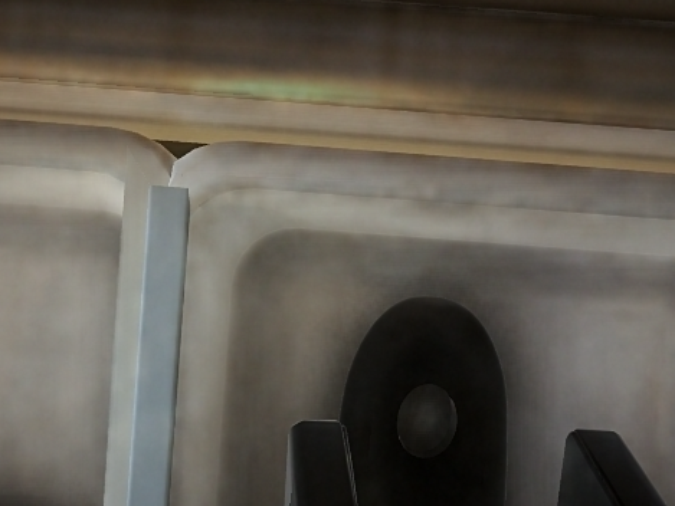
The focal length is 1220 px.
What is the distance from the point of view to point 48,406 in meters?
0.204

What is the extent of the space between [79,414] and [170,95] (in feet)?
0.314

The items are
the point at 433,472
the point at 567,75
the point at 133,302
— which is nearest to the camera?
the point at 567,75

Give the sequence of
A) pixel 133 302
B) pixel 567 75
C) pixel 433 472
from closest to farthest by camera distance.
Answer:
pixel 567 75
pixel 133 302
pixel 433 472

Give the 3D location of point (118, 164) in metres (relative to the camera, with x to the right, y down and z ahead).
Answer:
(-0.028, -0.011, 0.159)

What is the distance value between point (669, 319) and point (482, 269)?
0.106ft

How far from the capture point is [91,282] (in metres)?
0.203

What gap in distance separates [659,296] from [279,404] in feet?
0.215

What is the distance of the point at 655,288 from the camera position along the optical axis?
0.202 m

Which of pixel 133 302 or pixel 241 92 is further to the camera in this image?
pixel 133 302

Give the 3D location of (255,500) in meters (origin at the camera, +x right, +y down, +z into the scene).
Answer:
(-0.014, 0.041, 0.204)

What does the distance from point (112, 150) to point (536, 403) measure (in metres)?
0.086

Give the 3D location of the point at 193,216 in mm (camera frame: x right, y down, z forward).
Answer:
(-19, -5, 161)

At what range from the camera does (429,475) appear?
188mm

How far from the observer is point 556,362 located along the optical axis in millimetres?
203

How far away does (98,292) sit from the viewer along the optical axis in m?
0.203

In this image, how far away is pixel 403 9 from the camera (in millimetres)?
119

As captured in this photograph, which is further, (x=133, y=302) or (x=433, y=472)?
(x=433, y=472)

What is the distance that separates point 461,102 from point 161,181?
0.173 feet

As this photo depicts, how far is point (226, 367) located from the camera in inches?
7.70

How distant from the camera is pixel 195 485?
18.1cm

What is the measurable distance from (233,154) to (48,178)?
1.12 inches
